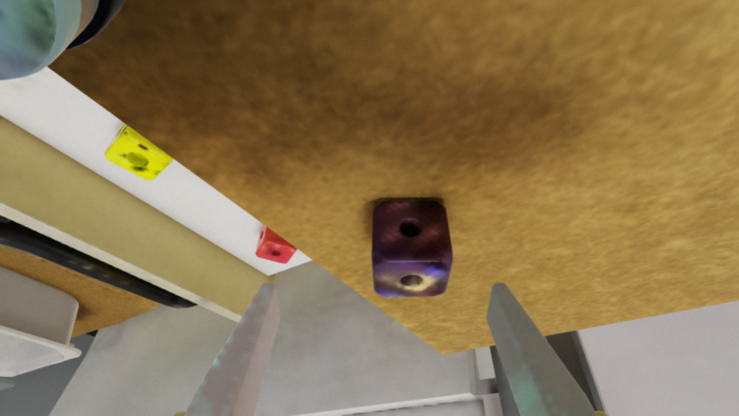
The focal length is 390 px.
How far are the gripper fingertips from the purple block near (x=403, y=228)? 49 mm.
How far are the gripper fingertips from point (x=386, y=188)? 59 mm.
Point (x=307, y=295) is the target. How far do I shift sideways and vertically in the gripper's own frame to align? 96 mm to the left, then 278 mm down.
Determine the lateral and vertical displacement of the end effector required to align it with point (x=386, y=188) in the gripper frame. 3 mm to the right, then 19 mm up.
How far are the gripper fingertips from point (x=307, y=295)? 440 mm.
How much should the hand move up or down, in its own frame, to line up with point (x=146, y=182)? 46 mm down.
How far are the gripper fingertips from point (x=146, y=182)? 296 mm.
